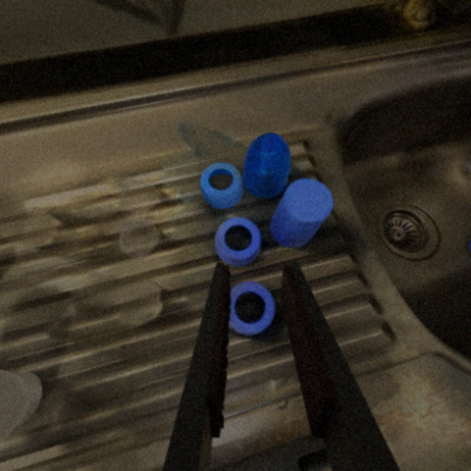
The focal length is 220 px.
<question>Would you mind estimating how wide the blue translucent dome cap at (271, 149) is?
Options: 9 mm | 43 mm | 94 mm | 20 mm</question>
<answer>43 mm</answer>
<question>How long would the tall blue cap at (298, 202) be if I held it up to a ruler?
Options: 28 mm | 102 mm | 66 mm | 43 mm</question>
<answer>66 mm</answer>
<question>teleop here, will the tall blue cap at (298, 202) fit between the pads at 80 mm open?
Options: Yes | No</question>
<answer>Yes</answer>
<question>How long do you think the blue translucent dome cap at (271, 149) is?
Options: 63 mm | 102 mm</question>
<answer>63 mm</answer>
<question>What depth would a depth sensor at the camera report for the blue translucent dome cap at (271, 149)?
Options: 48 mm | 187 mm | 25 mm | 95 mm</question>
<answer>187 mm</answer>
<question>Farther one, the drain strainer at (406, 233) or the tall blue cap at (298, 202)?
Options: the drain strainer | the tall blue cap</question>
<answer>the drain strainer</answer>
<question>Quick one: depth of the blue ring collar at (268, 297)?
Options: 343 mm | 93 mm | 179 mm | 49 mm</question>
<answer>179 mm</answer>
